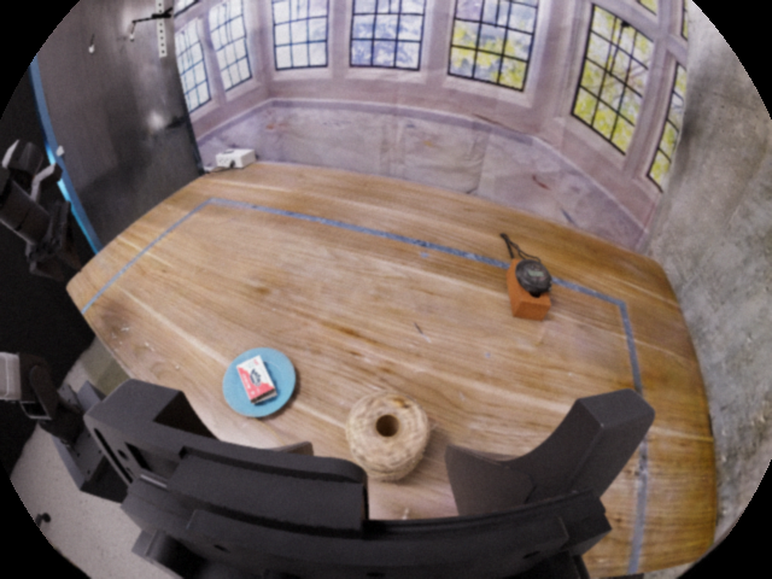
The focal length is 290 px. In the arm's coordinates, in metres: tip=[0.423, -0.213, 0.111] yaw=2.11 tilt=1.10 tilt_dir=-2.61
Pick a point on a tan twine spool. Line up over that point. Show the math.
Tan twine spool: pixel (392, 433)
Where the gripper would land: (378, 473)
Gap right in the image ≈ 0.013 m
Gap up in the image ≈ 0.043 m
Image right, in the arm's axes = (cos(yaw), sin(yaw)) = (cos(2.11), sin(2.11)) = (-0.513, 0.858)
Image up, in the arm's axes = (-sin(yaw), cos(yaw)) = (-0.858, -0.513)
Move = gap right * image right + gap up * image up = 0.013 * (-0.513, 0.858) + 0.043 * (-0.858, -0.513) = (-0.044, -0.011) m
Target = tip + move = (0.423, -0.213) + (-0.044, -0.011) = (0.379, -0.224) m
Distance to move = sqrt((-0.044)^2 + (-0.011)^2) = 0.045 m
Lined up before moving (within 0.02 m)? 0.045 >= 0.02, so no
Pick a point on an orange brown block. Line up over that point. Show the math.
Orange brown block: pixel (525, 303)
Where the gripper would land: (378, 473)
Gap right in the image ≈ 0.213 m
Gap up in the image ≈ 0.228 m
Image right, in the arm's axes = (cos(yaw), sin(yaw)) = (cos(2.11), sin(2.11)) = (-0.513, 0.858)
Image up, in the arm's axes = (-sin(yaw), cos(yaw)) = (-0.858, -0.513)
Move = gap right * image right + gap up * image up = 0.213 * (-0.513, 0.858) + 0.228 * (-0.858, -0.513) = (-0.305, 0.066) m
Target = tip + move = (0.423, -0.213) + (-0.305, 0.066) = (0.118, -0.147) m
Distance to move = sqrt((-0.305)^2 + 0.066^2) = 0.312 m
Lined up before moving (within 0.02 m)? 0.312 >= 0.02, so no
